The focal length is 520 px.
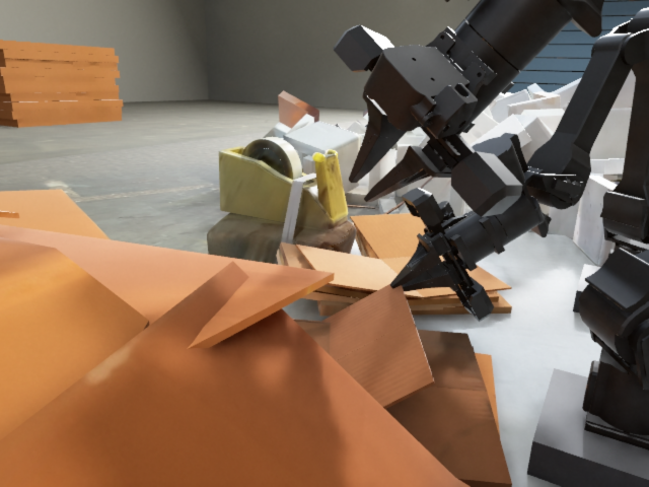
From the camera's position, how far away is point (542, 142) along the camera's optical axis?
45.73 inches

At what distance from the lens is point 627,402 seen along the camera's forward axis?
0.440 m

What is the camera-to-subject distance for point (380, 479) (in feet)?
0.876

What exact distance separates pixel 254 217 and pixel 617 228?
1.954 feet

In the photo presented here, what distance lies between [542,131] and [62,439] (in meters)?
1.195

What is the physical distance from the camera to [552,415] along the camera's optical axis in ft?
1.587

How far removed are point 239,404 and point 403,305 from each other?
41.4 cm

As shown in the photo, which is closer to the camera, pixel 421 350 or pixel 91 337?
pixel 91 337

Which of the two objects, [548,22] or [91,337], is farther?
[548,22]

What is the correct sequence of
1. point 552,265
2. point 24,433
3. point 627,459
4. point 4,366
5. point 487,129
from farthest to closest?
point 487,129 > point 552,265 > point 627,459 > point 4,366 > point 24,433

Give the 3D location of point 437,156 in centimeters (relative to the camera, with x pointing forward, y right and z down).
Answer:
(39.4, 8.7, -6.6)

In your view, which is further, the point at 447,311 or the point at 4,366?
the point at 447,311

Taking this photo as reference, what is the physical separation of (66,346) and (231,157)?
775 millimetres

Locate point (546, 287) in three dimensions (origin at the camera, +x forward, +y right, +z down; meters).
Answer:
(0.883, 0.382, 0.076)

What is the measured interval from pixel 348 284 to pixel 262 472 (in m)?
0.517

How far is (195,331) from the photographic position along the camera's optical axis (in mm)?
236

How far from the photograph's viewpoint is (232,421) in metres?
0.205

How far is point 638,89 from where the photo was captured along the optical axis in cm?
70.3

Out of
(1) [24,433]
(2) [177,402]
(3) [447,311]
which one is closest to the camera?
(1) [24,433]

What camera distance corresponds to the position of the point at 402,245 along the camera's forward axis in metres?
0.936

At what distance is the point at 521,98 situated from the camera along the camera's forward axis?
1.731 metres

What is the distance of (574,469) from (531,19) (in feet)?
1.186

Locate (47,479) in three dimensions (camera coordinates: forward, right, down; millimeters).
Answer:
(136, -72, 61)
